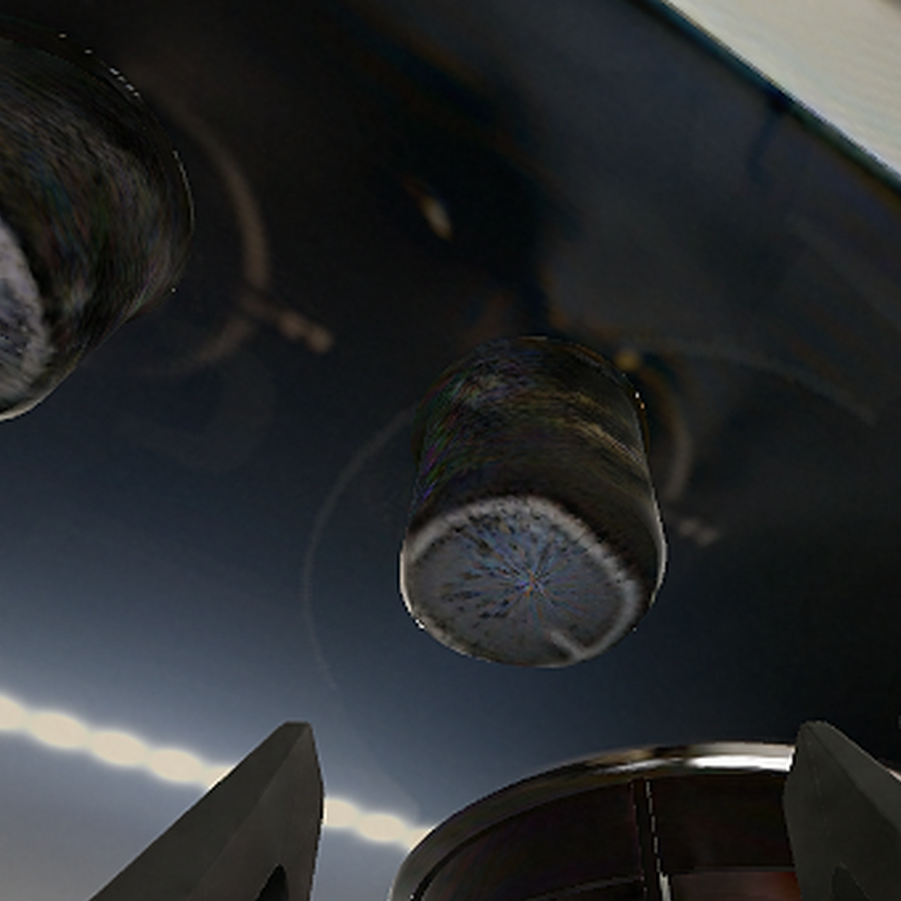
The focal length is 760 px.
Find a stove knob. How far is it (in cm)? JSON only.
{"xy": [571, 581], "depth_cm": 12.2}
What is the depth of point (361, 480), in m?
0.160
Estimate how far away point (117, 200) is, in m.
0.108
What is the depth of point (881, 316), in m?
0.138
